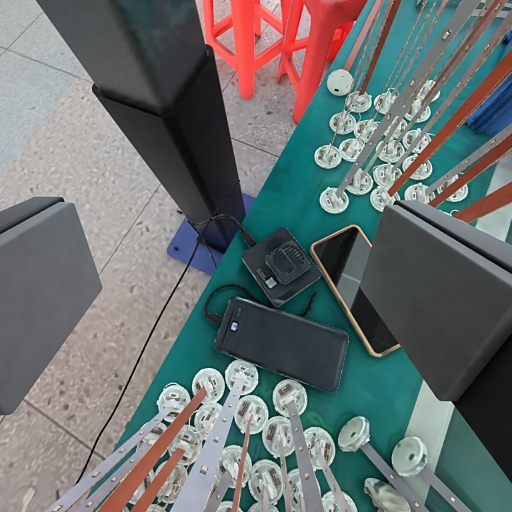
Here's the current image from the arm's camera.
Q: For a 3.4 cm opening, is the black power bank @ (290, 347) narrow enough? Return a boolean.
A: false
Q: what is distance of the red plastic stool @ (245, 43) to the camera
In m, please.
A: 1.129 m.
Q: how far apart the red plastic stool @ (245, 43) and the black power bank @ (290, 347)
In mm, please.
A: Estimated: 1349 mm.
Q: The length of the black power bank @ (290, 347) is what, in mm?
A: Estimated 156 mm.
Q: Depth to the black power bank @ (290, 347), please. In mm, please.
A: 310 mm.
